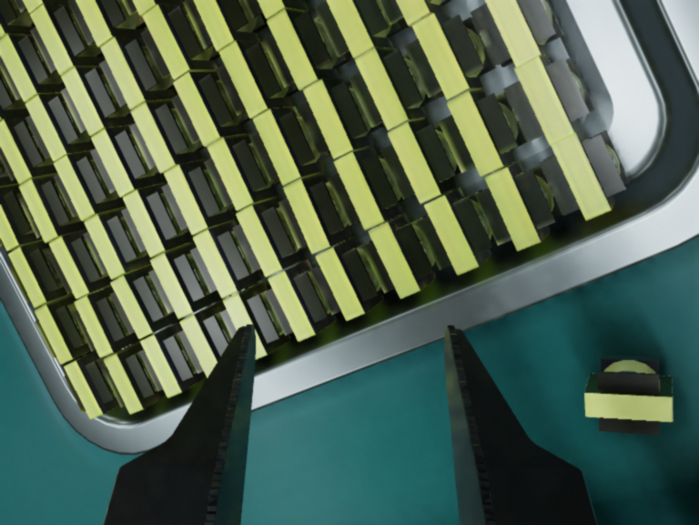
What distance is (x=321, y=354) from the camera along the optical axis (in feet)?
0.872

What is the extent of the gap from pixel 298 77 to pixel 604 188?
10.0cm

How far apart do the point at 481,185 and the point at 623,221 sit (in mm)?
49

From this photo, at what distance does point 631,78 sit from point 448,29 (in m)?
0.057

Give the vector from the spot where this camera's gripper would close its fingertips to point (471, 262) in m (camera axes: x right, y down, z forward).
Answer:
(0.037, -0.012, 0.104)

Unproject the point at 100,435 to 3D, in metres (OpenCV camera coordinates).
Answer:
(-0.103, 0.071, 0.313)

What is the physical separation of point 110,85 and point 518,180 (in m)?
0.149

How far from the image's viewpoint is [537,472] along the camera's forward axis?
0.095 metres

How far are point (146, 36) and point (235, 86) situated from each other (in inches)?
1.56

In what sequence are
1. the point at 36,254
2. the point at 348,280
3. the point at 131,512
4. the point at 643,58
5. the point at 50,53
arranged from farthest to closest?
the point at 36,254, the point at 50,53, the point at 348,280, the point at 643,58, the point at 131,512

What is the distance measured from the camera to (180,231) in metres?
0.283

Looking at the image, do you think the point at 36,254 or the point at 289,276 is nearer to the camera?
the point at 289,276

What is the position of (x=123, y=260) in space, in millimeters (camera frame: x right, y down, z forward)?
(-85, -1, 285)

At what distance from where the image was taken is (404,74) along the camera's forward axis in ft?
0.756

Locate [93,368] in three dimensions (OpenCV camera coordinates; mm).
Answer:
(-102, 42, 304)

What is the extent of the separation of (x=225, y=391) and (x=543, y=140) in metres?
0.162

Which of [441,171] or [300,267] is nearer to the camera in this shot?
[441,171]

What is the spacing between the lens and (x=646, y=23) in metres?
0.215

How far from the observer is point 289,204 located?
255 mm

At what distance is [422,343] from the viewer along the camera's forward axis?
251 mm

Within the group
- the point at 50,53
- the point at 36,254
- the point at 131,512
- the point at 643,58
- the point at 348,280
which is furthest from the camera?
the point at 36,254

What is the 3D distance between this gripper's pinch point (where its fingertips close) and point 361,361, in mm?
134

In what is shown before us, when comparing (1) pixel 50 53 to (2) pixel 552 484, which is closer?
(2) pixel 552 484

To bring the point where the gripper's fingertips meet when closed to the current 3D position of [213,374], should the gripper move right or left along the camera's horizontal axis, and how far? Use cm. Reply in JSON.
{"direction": "left", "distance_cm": 2.0}

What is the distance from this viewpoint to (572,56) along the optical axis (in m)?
0.231

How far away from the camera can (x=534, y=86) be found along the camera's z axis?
213mm

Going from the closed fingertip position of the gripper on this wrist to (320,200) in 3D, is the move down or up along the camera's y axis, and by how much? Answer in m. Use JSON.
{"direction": "up", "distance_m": 0.032}
